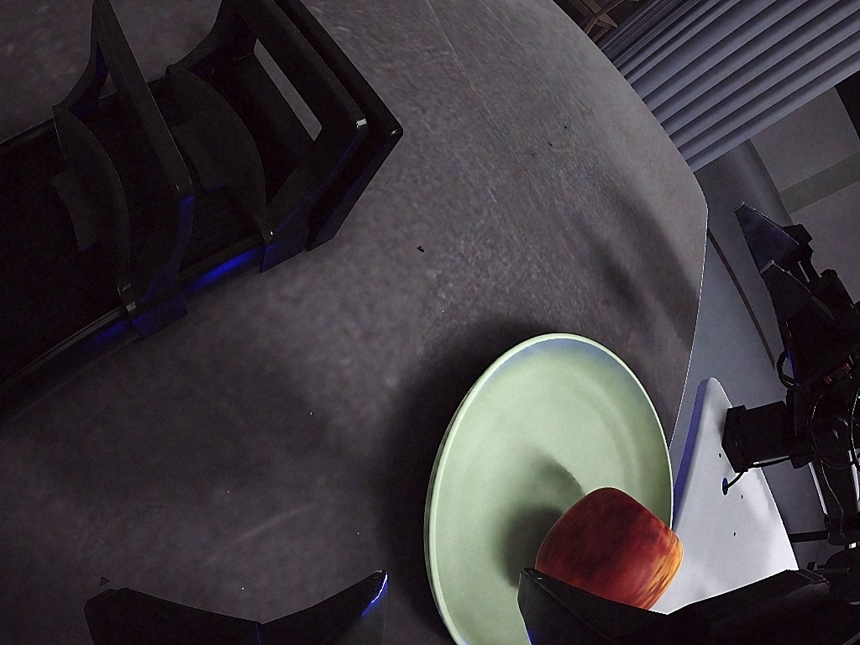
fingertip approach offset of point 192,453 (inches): 1.0
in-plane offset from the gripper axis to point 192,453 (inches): left 3.8; up 1.3
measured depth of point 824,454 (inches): 10.7
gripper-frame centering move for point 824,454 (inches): right 15.5; down 1.4
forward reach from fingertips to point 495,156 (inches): 5.9
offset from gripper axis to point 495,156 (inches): right 1.6; up 8.5
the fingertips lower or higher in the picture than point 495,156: lower
